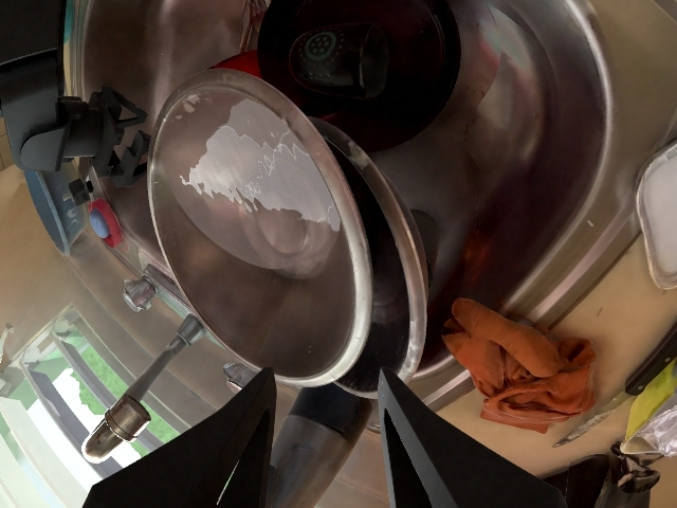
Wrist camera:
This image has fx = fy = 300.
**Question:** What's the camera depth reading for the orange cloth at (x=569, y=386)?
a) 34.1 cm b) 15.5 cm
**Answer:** b

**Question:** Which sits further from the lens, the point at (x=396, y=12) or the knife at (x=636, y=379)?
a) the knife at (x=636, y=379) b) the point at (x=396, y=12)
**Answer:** b

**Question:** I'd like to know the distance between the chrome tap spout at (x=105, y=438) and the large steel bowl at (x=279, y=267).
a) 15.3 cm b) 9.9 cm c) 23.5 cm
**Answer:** c

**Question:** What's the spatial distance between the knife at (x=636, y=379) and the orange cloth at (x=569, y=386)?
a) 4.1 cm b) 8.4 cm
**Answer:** b

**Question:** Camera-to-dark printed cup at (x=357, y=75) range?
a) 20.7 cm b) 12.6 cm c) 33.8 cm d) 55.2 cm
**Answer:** a

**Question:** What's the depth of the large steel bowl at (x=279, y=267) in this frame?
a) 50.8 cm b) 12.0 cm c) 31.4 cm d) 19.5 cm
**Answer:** c

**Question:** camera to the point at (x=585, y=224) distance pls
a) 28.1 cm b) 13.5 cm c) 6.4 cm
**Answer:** b

